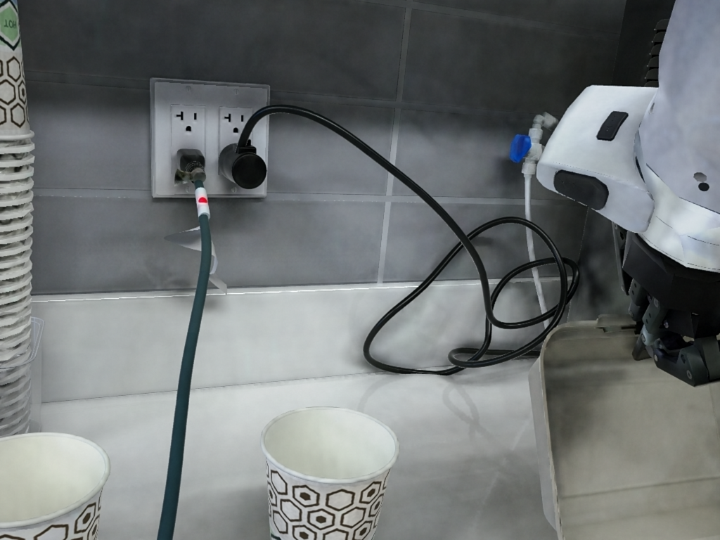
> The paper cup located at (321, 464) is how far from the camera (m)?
0.477
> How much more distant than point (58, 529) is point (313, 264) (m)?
0.416
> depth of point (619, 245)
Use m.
0.468
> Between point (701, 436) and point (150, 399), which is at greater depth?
point (150, 399)
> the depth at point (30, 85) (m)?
0.605
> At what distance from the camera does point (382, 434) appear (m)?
0.454
